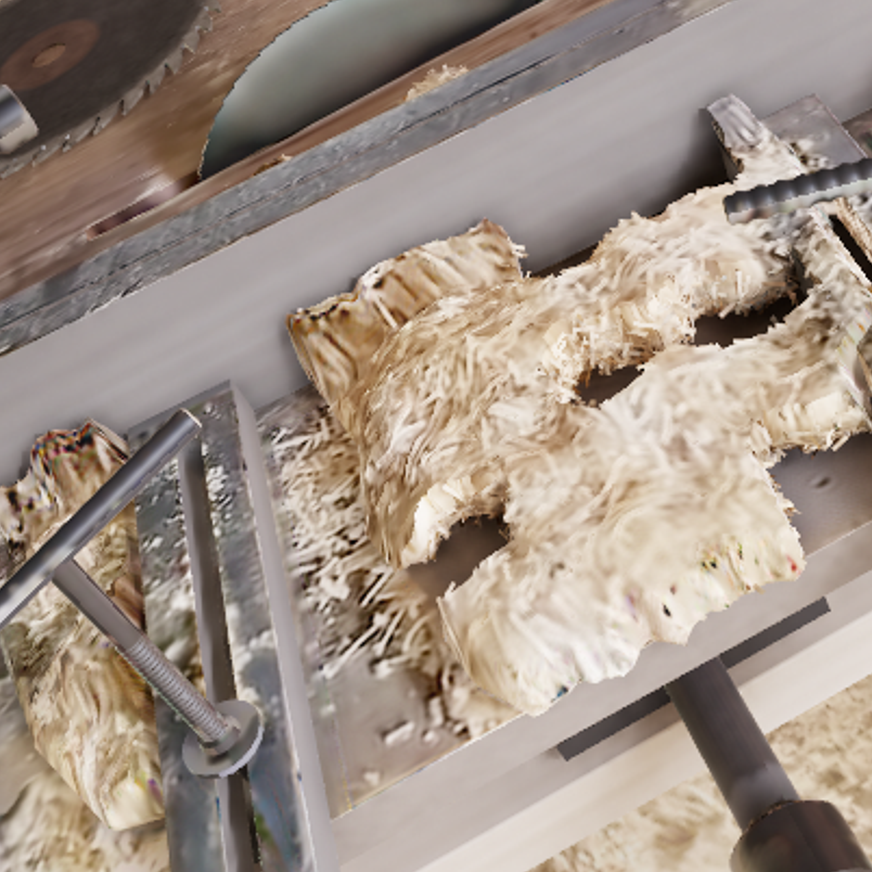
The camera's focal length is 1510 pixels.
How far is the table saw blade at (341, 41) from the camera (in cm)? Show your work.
Physical size ≈ 5.9 cm
Edge pixels: (323, 6), (368, 92)
Size in pixels = √((368 − 323)² + (92 − 6)²) = 97 px
Depth = focal length × physical size / size in pixels = 1510 × 5.9 / 97 = 91.8 cm
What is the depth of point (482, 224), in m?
0.681
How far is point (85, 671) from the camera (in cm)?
59.2
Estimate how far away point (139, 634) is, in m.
0.502
